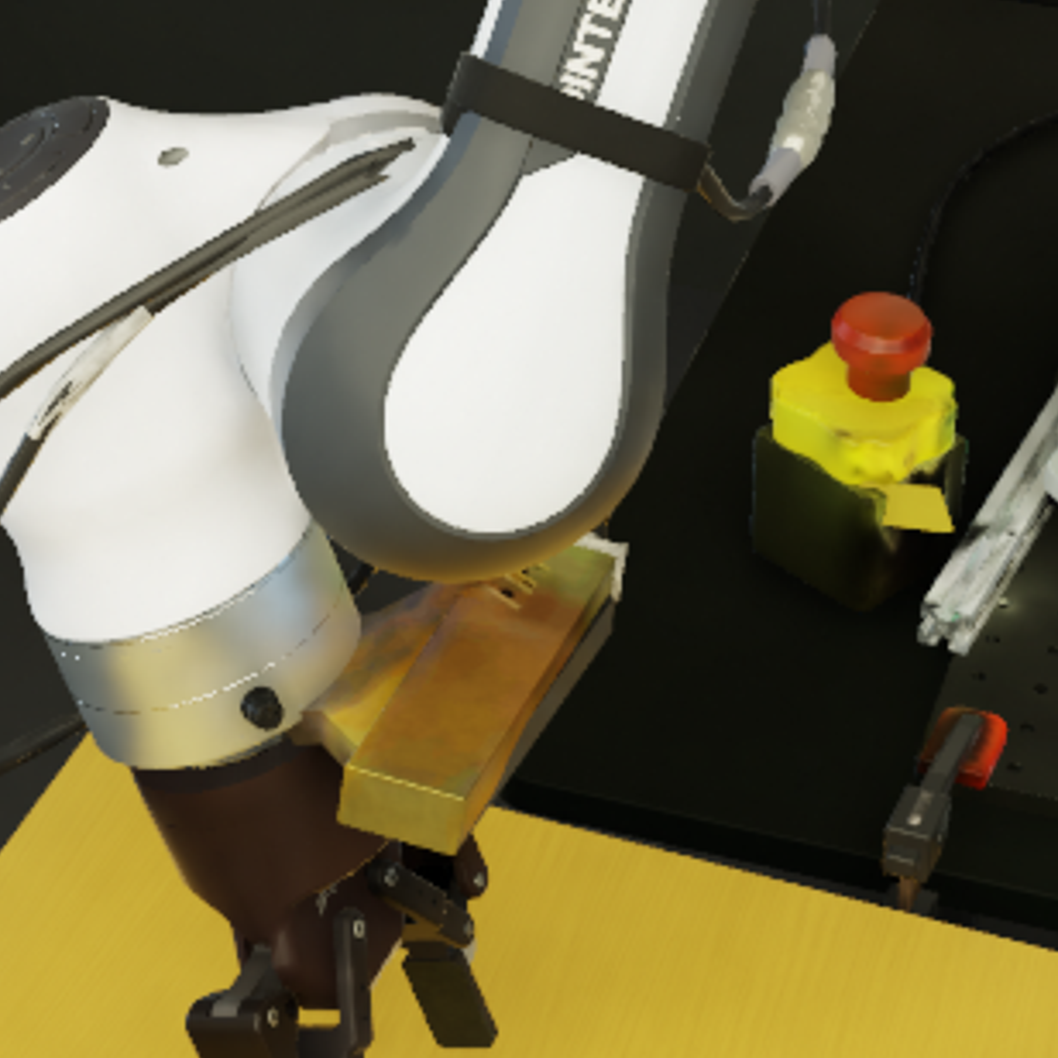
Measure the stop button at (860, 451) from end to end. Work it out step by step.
Real size ~ 13.1 cm
Edge pixels: (845, 605), (876, 292)
Apparent size = sqrt((876 - 845)**2 + (605 - 292)**2) = 315 px
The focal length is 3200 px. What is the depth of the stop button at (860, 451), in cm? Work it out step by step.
Depth = focal length * real size / apparent size = 3200 * 13.1 / 315 = 133.1 cm
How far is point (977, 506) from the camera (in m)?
1.402
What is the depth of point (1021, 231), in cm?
156.5
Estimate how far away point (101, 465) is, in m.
0.874
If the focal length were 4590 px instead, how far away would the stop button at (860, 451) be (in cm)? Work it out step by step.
Depth = focal length * real size / apparent size = 4590 * 13.1 / 315 = 190.9 cm
